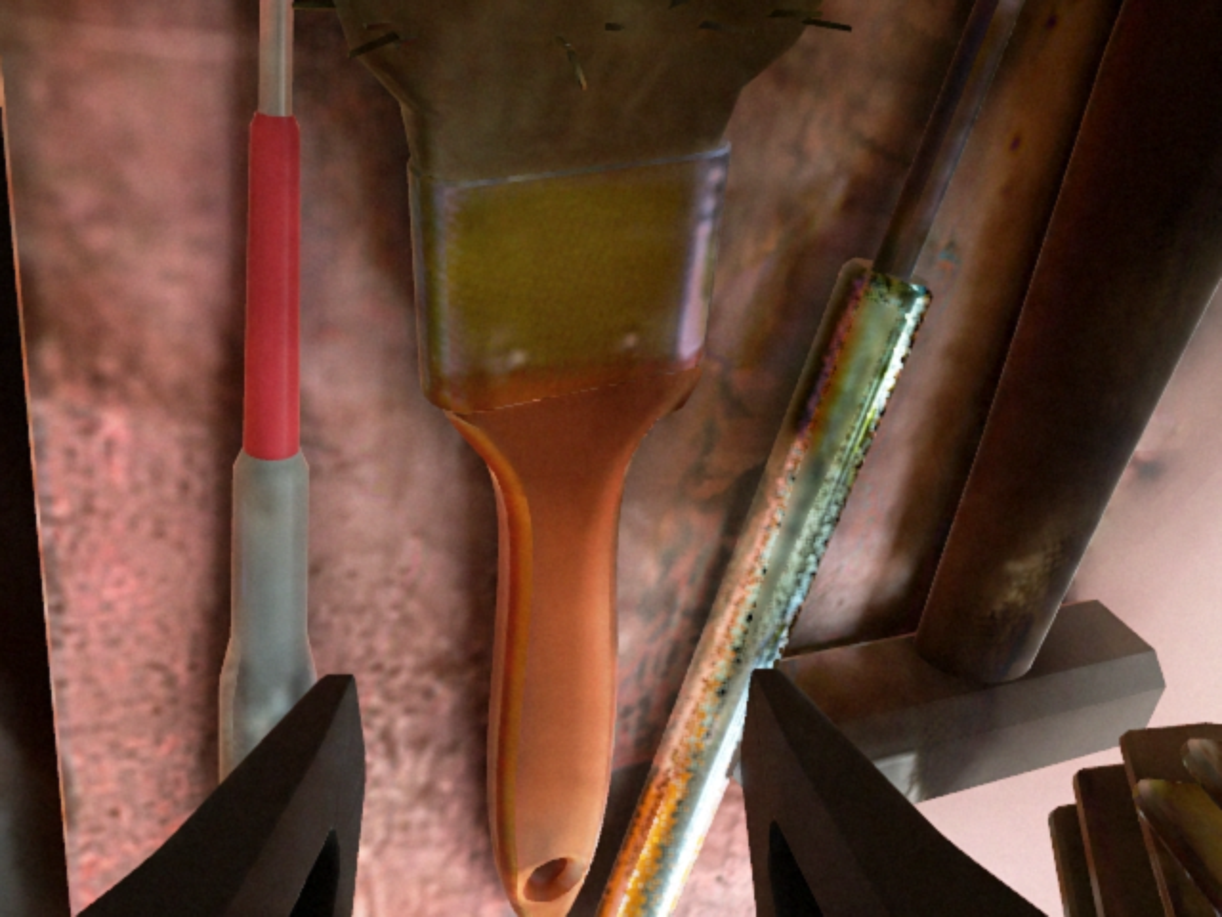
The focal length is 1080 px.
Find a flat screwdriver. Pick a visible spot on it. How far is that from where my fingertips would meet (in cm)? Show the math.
Where the fingertips would meet: at (554, 715), depth ≈ 11.3 cm
Flat screwdriver: at (650, 856), depth ≈ 18.5 cm
Ahead = object depth − fingertip depth = 18.5 − 11.3 = 7.2 cm
Right of the fingertips ≈ 1.3 cm
Down from the fingertips ≈ 4.1 cm
Straight-line distance = √(ahead² + right² + down²) = √(7.2² + 1.3² + 4.1²) = 8.4 cm
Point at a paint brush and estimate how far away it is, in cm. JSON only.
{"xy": [571, 234], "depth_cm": 10.8}
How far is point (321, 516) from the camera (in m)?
0.136
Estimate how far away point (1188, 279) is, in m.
0.156
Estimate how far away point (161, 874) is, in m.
0.073
